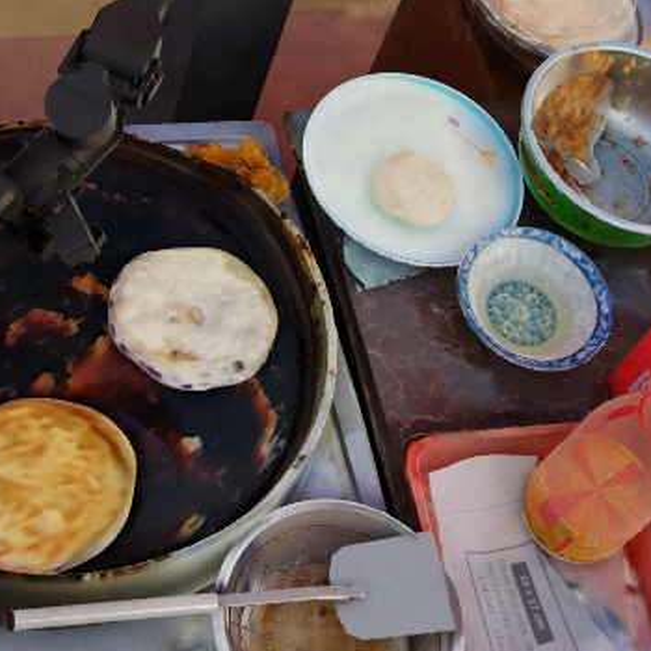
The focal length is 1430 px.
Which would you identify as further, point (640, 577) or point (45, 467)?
point (640, 577)

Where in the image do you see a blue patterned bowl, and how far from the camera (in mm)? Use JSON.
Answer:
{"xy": [529, 294], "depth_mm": 1605}

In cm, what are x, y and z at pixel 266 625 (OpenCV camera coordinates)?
(-5.5, 28.3, 135.7)

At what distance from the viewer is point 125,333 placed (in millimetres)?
1436

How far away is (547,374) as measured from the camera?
1.573m

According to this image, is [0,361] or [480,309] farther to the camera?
[480,309]

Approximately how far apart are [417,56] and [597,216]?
55.5 cm

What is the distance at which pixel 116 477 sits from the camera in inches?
52.92

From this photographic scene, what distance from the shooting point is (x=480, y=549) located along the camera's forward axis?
56.75 inches

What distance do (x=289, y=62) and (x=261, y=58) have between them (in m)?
0.685

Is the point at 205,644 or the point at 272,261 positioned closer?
the point at 205,644

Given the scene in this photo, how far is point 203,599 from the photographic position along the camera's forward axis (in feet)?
4.197

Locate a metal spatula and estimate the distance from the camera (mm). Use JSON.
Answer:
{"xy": [404, 603], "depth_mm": 1339}

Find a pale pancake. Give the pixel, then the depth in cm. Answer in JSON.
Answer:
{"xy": [220, 309], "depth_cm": 148.1}

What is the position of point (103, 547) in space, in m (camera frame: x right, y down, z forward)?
(-0.204, 0.204, 1.312)

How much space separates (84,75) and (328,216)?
1.522 feet

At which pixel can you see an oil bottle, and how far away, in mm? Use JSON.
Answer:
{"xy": [597, 469], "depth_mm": 1317}

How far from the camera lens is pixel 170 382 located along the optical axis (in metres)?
1.424

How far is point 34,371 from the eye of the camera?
140.3 cm

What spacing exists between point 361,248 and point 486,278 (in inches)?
5.58

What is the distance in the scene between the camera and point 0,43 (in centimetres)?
249.2
